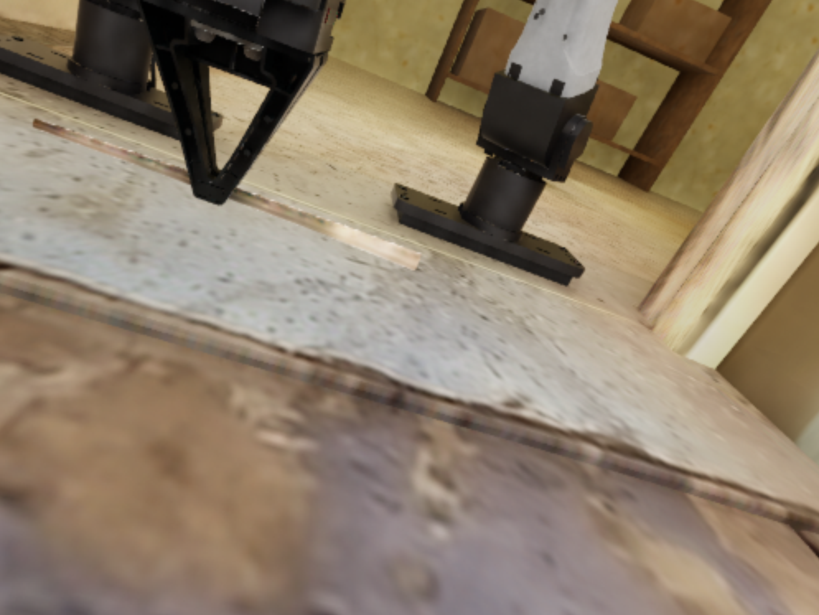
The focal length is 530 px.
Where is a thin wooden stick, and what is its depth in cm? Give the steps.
Location: (256, 201)
Opposite edges: (232, 192), (418, 262)
Size in the image = √((418 − 232)² + (262 − 192)²) = 199 px
True size ≈ 9.2 cm
Depth = focal length × true size / size in the image = 530 × 9.2 / 199 = 24.5 cm
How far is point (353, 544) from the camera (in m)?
0.176
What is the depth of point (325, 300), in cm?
30.7
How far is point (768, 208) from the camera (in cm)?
42.1
